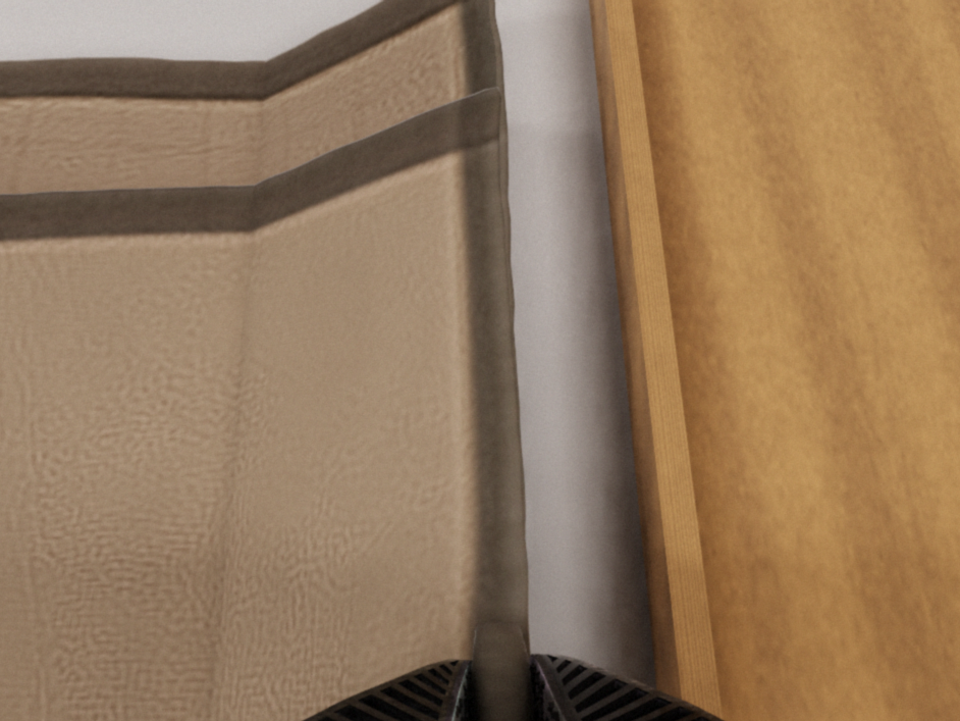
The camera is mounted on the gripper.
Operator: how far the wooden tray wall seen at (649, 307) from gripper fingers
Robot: ~10.9 cm
